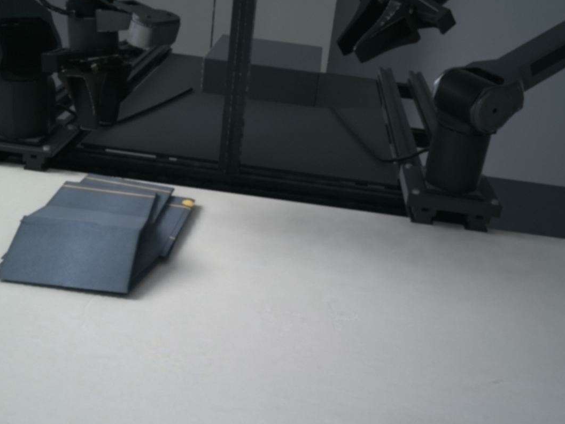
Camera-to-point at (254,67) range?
138.1 cm, roughly.
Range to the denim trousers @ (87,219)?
79.0 cm, roughly.
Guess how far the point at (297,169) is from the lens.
Roughly 108.6 cm from the viewpoint.
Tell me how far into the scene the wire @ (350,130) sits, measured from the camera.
Looks like 128.2 cm.
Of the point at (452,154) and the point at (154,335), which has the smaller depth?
It looks like the point at (154,335) is nearer.
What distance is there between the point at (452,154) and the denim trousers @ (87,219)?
Just about 46.6 cm.
